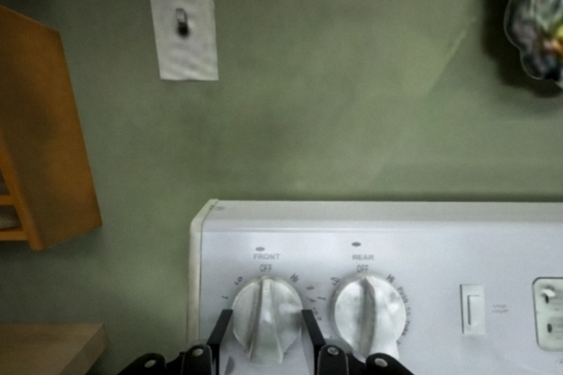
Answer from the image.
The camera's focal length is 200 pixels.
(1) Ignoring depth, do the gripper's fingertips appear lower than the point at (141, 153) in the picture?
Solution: Yep.
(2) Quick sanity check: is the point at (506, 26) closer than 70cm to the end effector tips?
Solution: yep
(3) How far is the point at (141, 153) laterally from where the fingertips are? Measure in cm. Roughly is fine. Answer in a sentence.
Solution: The left/right gap between the gripper fingers and the point at (141, 153) measures 17cm left.
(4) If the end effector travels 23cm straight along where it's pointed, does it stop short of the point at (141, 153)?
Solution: nope
